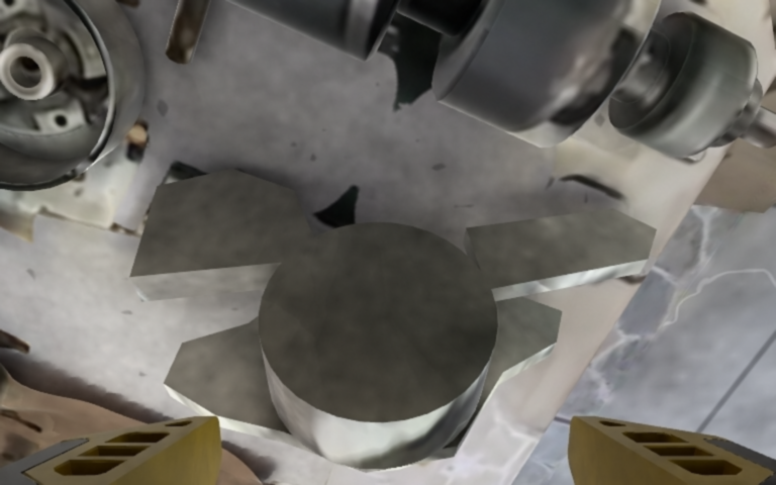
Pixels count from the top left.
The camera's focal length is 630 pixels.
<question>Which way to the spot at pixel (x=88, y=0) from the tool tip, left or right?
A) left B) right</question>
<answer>A)</answer>
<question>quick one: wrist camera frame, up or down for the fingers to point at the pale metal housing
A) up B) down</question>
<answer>A)</answer>
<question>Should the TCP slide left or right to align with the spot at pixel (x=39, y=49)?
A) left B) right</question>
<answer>A)</answer>
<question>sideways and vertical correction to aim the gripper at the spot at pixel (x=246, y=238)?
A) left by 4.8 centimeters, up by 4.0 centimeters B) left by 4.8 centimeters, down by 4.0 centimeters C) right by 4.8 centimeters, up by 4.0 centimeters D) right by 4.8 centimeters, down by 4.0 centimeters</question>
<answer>A)</answer>
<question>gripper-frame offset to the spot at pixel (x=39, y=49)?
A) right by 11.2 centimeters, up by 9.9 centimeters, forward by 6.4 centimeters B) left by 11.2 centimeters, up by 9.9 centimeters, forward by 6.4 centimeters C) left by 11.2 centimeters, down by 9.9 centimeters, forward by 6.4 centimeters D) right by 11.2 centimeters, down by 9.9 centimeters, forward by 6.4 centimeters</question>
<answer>B)</answer>
